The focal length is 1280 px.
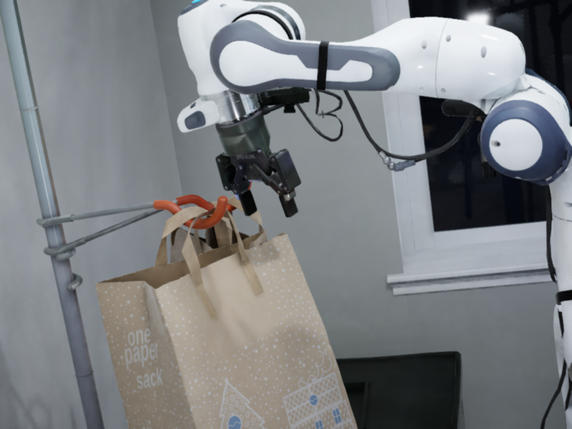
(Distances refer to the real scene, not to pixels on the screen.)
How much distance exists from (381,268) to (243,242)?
1.417m

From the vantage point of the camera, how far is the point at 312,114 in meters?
3.256

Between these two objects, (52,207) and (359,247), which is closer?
(52,207)

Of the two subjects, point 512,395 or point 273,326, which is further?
point 512,395

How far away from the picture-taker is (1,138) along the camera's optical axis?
7.349 feet

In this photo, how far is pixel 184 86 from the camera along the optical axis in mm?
3273

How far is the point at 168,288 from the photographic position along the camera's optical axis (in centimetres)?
178.2

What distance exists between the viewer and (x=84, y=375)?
209.3 cm

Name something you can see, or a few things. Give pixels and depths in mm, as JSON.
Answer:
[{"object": "brown paper bag", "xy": [168, 356], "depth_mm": 1790}, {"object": "pole stand", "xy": [24, 84], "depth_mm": 1955}]

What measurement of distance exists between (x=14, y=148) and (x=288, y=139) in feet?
3.641

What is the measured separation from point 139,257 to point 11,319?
780 millimetres

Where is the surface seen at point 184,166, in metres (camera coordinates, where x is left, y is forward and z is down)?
(0.265, 3.335, -0.126)

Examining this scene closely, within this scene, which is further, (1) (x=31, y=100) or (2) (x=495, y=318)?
(2) (x=495, y=318)

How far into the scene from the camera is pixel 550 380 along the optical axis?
133.69 inches

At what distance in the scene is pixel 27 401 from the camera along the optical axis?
2.240 meters

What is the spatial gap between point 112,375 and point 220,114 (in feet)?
3.308

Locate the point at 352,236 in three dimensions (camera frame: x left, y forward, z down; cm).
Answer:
(-17.3, 333.9, 5.6)

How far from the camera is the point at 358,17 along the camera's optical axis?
10.404 ft
